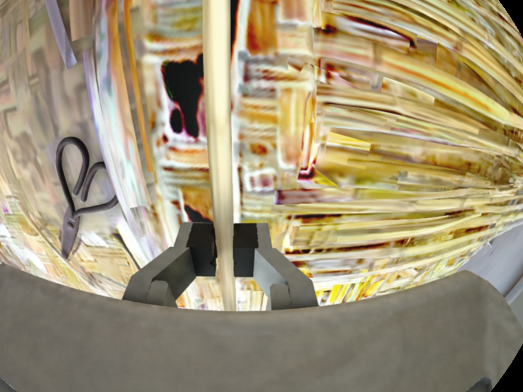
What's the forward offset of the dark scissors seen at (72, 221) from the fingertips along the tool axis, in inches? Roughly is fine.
2 in
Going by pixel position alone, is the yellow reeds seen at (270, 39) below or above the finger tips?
above
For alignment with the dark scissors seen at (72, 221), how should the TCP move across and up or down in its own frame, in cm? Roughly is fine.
left 15 cm; down 4 cm
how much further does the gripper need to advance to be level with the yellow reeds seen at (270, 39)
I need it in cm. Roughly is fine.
6 cm
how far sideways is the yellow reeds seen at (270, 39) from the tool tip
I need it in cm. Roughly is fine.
right 2 cm
